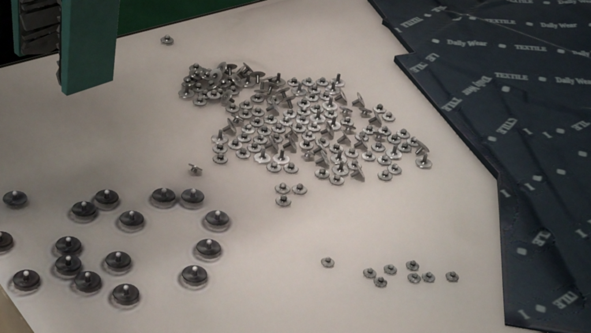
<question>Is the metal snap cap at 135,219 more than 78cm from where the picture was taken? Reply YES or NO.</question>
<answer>NO.</answer>
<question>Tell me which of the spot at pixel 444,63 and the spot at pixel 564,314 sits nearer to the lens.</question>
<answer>The spot at pixel 564,314.</answer>
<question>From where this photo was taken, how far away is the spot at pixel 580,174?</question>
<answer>59.1cm.</answer>
